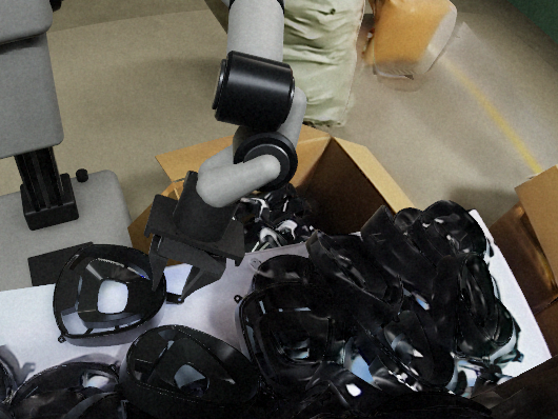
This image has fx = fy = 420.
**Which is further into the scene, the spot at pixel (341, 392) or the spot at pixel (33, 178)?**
spot at pixel (33, 178)

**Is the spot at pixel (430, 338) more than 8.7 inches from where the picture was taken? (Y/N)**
Y.

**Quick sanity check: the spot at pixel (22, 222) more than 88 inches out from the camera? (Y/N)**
N.

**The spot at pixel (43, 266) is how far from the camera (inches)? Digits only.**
41

